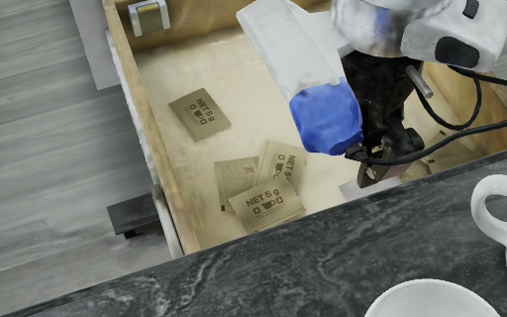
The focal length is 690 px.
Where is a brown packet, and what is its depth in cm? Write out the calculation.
Location: (288, 163)
Edge pixels: (258, 162), (301, 172)
Apparent span = sqrt((301 - 258)^2 + (172 - 162)^2) = 44 px
Physical span: about 4.5 cm
Depth = focal length * physical span / apparent span = 690 * 4.5 / 44 = 70.6 cm
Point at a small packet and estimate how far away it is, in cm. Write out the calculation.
Location: (241, 179)
Edge pixels: (218, 187), (253, 182)
Apparent span = sqrt((253 - 218)^2 + (187 - 182)^2) = 35 px
Physical span: about 3.6 cm
Depth = focal length * physical span / apparent span = 690 * 3.6 / 35 = 71.0 cm
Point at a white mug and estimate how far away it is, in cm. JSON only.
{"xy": [490, 187], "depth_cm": 42.0}
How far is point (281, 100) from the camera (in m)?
0.762
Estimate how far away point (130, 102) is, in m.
0.718
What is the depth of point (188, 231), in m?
0.577
